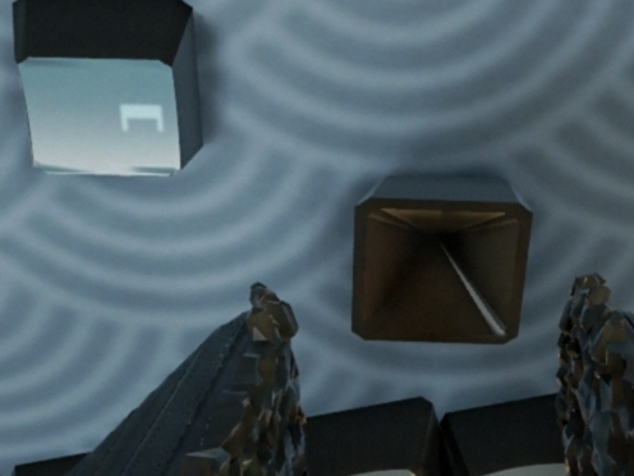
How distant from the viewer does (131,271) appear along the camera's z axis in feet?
0.437

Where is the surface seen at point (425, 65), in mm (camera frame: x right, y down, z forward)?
(11, -18, 117)

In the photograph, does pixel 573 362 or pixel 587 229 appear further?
pixel 587 229

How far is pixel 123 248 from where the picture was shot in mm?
132

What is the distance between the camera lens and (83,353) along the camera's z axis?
5.52 inches

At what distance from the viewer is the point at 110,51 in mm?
109

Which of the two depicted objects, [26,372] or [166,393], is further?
[26,372]

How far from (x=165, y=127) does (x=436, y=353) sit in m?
0.045

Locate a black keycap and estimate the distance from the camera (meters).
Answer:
(460,237), 0.122 meters

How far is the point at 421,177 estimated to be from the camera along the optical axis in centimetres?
12.2

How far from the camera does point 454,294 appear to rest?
0.405 feet

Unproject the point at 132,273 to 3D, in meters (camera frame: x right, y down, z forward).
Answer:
(-0.021, 0.004, 0.133)

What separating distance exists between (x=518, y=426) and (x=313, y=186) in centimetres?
4.0

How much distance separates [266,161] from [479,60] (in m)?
0.026

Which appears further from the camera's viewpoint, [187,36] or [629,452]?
[187,36]

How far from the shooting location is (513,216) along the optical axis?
0.114 m

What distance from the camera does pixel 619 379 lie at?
0.079 m

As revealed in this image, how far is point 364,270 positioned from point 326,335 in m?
0.020
